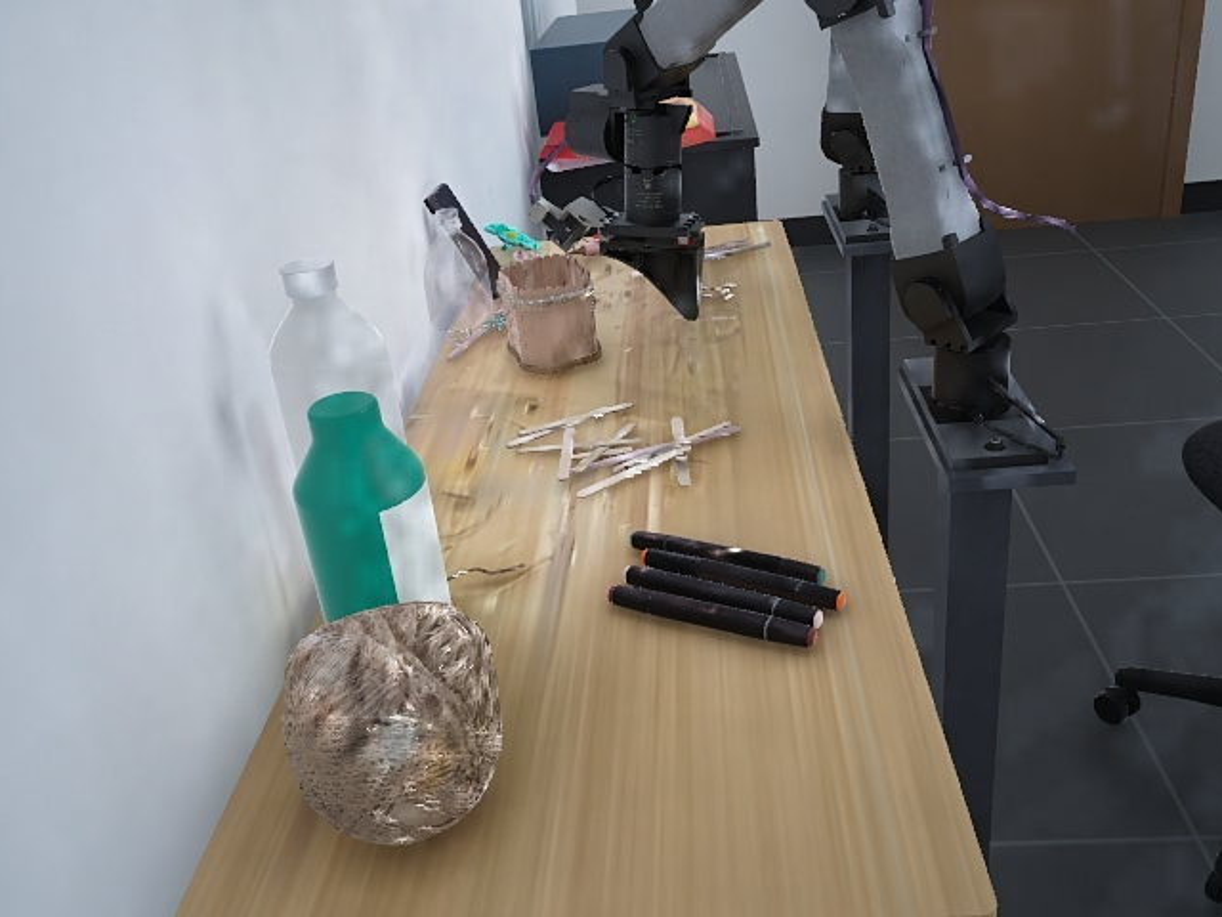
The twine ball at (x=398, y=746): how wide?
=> My estimate is 11.1 cm.
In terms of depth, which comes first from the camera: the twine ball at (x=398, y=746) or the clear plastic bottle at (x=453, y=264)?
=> It's the twine ball.
